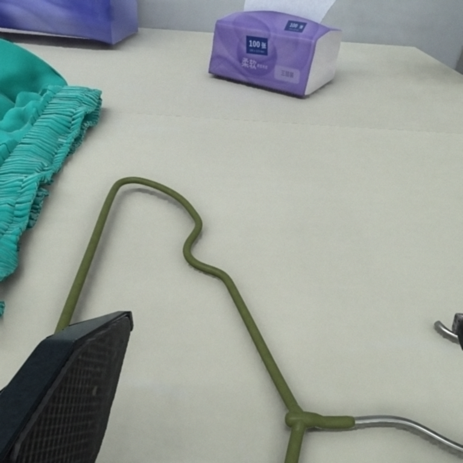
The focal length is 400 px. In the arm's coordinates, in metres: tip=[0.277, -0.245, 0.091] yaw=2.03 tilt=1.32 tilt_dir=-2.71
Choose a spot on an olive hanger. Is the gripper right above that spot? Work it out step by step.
Olive hanger: at (295, 419)
Spot straight below the gripper: (266, 419)
Offset right in the image: about 0.009 m
Offset up in the image: about -0.003 m
Image right, in the arm's axes = (cos(yaw), sin(yaw)) = (cos(2.03), sin(2.03)) = (-0.443, 0.896)
Image up, in the arm's axes = (-sin(yaw), cos(yaw)) = (-0.896, -0.443)
Move = offset right * image right + offset up * image up = 0.009 * (-0.443, 0.896) + (-0.003) * (-0.896, -0.443) = (-0.001, 0.009) m
Goal = tip + move = (0.277, -0.245) + (-0.001, 0.009) = (0.276, -0.236) m
Length of the move = sqrt((-0.001)^2 + 0.009^2) = 0.009 m
Lined up (within 0.02 m)? 0.009 < 0.02, so yes
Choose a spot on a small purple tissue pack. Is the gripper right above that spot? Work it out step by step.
Small purple tissue pack: at (286, 55)
Spot straight below the gripper: (266, 419)
Offset right in the image: about 0.021 m
Offset up in the image: about 0.363 m
Image right, in the arm's axes = (cos(yaw), sin(yaw)) = (cos(2.03), sin(2.03)) = (-0.443, 0.896)
Image up, in the arm's axes = (-sin(yaw), cos(yaw)) = (-0.896, -0.443)
Move = offset right * image right + offset up * image up = 0.021 * (-0.443, 0.896) + 0.363 * (-0.896, -0.443) = (-0.335, -0.142) m
Goal = tip + move = (0.277, -0.245) + (-0.335, -0.142) = (-0.058, -0.387) m
Length of the move = sqrt((-0.335)^2 + (-0.142)^2) = 0.364 m
Lined up (within 0.02 m)? 0.364 >= 0.02, so no
